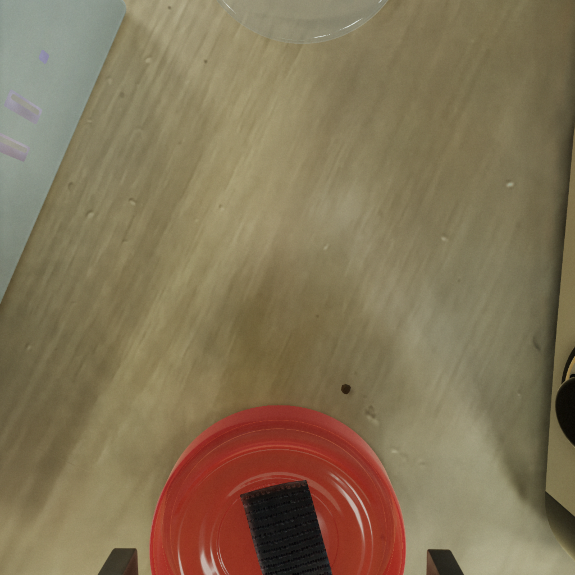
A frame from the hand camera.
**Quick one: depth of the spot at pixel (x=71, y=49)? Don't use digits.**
One hundred seven millimetres.

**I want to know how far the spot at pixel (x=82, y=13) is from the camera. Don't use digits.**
One hundred five millimetres.

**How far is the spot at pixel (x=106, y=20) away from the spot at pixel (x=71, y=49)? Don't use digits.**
Nineteen millimetres.

